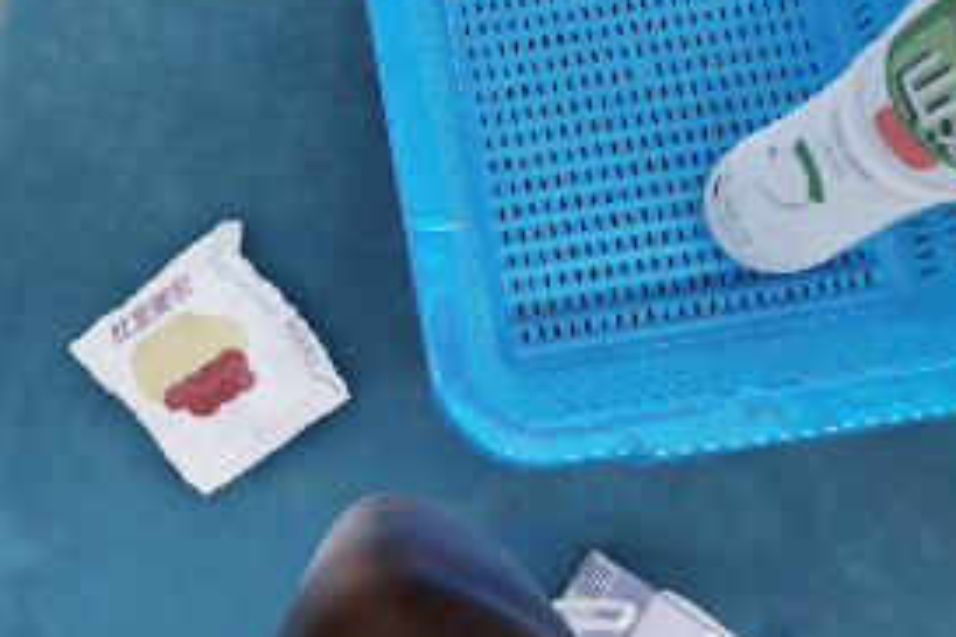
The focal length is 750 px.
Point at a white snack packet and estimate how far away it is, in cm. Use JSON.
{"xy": [243, 404], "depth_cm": 33.3}
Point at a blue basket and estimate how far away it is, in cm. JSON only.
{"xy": [758, 376], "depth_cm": 27.7}
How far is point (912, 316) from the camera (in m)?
0.339
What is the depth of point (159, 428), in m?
0.333
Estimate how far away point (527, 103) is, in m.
0.371
